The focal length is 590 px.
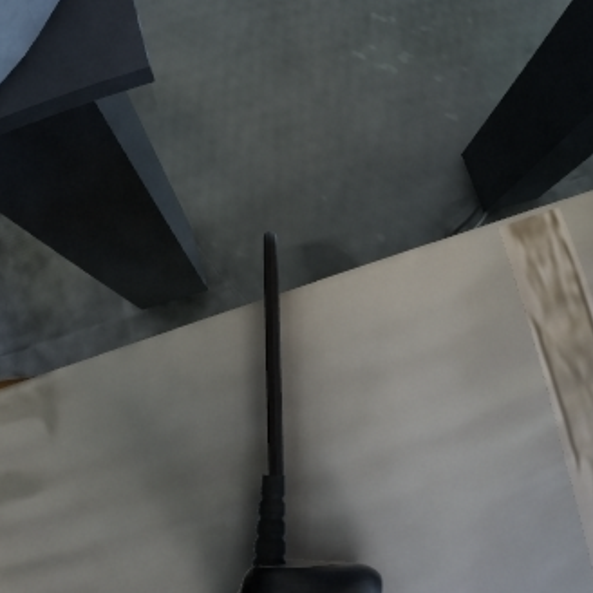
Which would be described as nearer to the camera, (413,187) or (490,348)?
(490,348)

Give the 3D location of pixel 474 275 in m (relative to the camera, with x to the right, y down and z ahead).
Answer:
(0.065, -0.008, 0.212)

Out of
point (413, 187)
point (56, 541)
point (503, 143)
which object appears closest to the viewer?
point (56, 541)

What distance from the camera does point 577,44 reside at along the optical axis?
22.83 inches

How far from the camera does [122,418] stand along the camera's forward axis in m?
0.20

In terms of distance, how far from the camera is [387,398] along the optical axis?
8.00 inches

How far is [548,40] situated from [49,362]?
34.74 inches

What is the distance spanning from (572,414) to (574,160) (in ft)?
2.33

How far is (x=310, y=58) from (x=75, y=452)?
98.1cm

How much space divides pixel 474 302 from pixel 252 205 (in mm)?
802

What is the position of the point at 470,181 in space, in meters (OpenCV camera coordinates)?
(0.308, -0.203, 1.008)

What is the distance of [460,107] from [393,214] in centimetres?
25.4

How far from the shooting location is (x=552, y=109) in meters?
0.68

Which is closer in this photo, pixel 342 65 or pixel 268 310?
pixel 268 310

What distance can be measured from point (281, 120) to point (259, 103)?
51mm

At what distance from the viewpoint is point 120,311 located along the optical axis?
3.107ft

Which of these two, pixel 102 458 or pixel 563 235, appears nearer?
pixel 102 458

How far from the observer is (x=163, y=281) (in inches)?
31.58

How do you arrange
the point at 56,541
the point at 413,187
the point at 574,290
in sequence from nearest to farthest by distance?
the point at 56,541 < the point at 574,290 < the point at 413,187

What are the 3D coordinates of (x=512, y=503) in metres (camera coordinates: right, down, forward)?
(0.079, 0.075, 0.198)

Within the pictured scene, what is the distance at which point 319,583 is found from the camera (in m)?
0.16

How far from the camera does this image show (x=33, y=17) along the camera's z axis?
0.678 ft

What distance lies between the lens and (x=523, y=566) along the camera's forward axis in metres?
0.19
